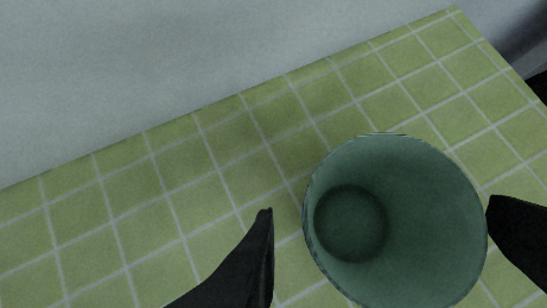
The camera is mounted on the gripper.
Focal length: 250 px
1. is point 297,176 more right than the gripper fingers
No.
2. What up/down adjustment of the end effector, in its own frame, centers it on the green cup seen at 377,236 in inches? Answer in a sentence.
It's 1.7 inches down.
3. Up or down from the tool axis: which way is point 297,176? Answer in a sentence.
For pointing at point 297,176, the required vertical shift in the tool frame is down.
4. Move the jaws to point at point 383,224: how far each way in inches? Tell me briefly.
1.0 inches right and 1.5 inches down, then it's aligned.
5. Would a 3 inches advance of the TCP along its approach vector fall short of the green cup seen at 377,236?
No.
